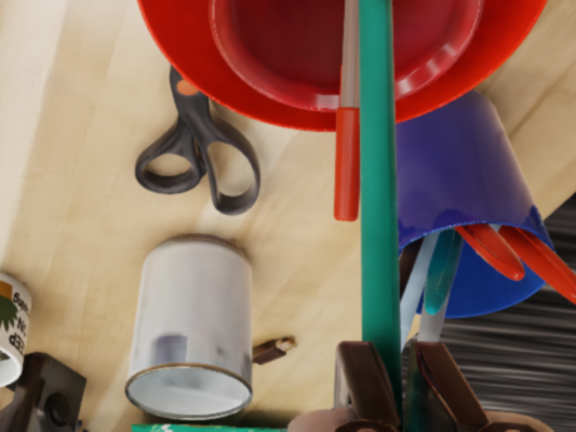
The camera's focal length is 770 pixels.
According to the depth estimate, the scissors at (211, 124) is 0.394m from the camera.
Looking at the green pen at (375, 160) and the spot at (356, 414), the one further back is the green pen at (375, 160).
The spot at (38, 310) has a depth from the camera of 0.566m.
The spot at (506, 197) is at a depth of 0.343m.
